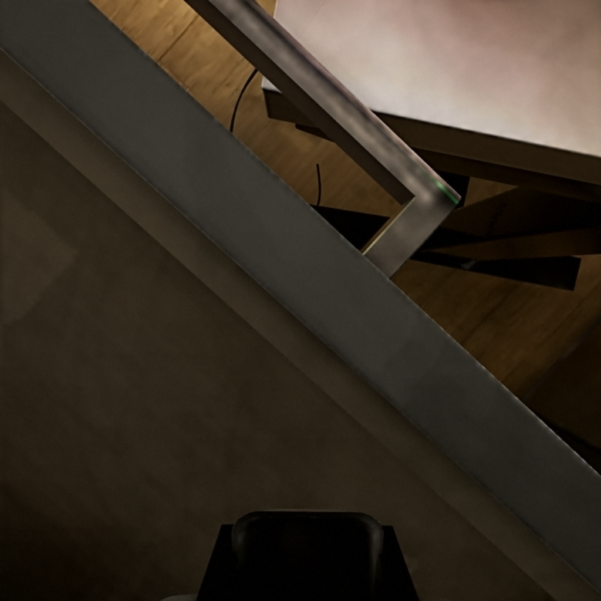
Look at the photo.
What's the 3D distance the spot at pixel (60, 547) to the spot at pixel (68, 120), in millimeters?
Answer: 207 mm
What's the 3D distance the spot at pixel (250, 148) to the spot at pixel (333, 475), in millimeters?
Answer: 862 mm
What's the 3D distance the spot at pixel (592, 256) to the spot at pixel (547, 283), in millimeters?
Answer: 216 mm
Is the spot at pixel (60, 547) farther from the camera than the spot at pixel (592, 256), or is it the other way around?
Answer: the spot at pixel (592, 256)
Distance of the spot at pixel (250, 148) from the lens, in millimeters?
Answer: 936 mm
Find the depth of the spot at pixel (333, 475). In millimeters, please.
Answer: 206 mm
